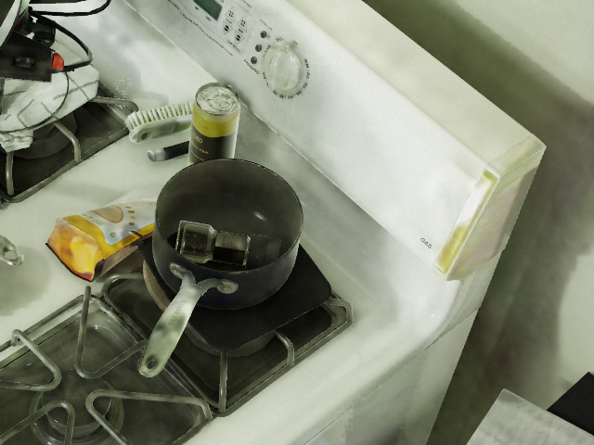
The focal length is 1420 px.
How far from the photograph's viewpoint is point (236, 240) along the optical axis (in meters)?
1.61

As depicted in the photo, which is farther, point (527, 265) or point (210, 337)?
point (527, 265)

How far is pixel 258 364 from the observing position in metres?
1.65

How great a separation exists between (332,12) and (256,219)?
26.0cm

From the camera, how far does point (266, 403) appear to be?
1.59 metres

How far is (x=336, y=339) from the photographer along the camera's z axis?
5.446ft

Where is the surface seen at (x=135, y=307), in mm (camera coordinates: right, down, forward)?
(-190, 100, 1674)

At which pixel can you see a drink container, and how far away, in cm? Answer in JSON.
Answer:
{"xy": [209, 107], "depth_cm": 166.8}

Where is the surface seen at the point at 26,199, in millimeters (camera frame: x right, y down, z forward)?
(-329, -28, 1732)

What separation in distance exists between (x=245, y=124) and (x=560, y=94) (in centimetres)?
39.3

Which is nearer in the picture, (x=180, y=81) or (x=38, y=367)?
(x=38, y=367)

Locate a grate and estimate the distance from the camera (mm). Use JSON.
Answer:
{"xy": [80, 158], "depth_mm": 1773}

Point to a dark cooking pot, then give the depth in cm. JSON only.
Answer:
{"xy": [248, 184], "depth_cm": 165.8}

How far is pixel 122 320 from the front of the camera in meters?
1.64

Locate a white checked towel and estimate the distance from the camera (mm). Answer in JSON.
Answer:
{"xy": [83, 88], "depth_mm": 1795}

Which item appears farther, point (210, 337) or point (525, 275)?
point (525, 275)

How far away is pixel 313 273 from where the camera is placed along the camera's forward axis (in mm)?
1647

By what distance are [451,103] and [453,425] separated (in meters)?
0.80

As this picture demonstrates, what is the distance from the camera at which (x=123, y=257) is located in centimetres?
164.7

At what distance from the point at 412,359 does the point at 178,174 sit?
1.155ft

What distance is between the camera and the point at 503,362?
2.02 m
